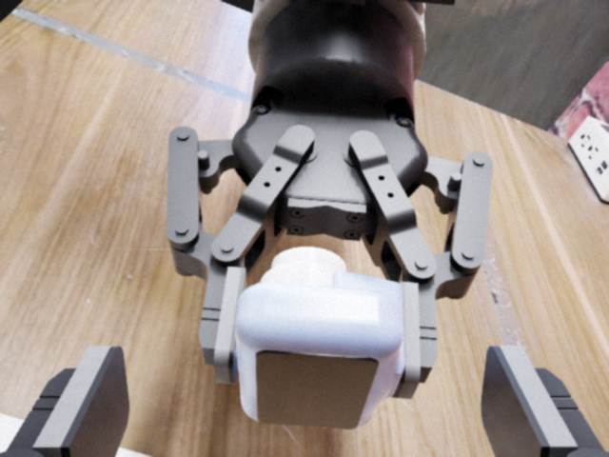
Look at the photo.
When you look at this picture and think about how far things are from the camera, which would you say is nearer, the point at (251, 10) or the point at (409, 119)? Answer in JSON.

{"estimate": "point at (409, 119)"}

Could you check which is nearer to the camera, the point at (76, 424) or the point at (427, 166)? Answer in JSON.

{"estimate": "point at (76, 424)"}

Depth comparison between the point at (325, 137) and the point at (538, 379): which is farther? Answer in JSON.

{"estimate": "point at (325, 137)"}

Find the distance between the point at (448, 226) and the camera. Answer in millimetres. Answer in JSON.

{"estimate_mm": 281}

